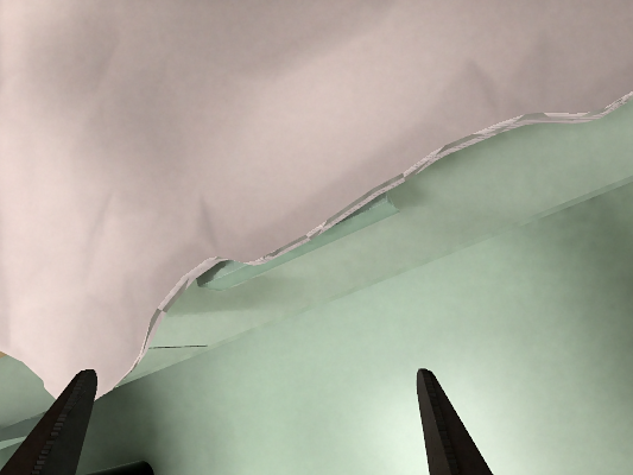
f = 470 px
Pixel x=487, y=406 is at a depth of 69.3 centimetres.
The real-world distance between pixel x=412, y=101 and pixel x=487, y=406 is approximately 60.3 centimetres.
Relative to the camera, pixel x=333, y=247 sits at a depth of 37.0 centimetres.
Pixel x=624, y=32 sits 19.3 centimetres from the camera.
From the look of it, pixel x=412, y=101 is 21.4 centimetres from the camera.
